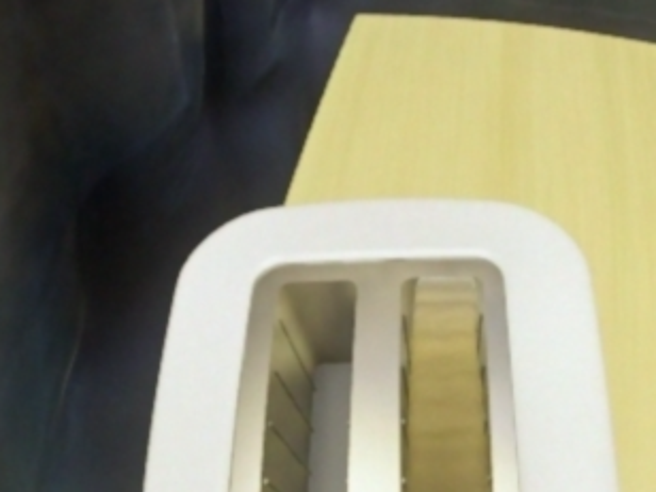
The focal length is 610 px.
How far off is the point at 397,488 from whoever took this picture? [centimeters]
15.3 centimeters from the camera.
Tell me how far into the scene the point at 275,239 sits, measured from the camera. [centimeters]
That's 20.7 centimeters.
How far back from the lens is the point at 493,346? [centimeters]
17.3 centimeters from the camera.
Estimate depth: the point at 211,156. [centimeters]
The camera is 72.2 centimeters from the point at 211,156.
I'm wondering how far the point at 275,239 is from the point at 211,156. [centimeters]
Somewhere around 54.0 centimeters.
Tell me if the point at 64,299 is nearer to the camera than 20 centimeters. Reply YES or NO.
NO.
